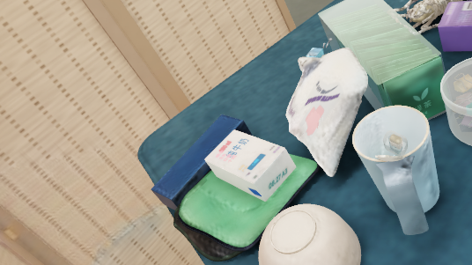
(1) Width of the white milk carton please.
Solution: Approximately 75 mm.
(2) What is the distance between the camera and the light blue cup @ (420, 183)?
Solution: Approximately 468 mm.
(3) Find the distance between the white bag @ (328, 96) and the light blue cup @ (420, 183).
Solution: Approximately 159 mm.
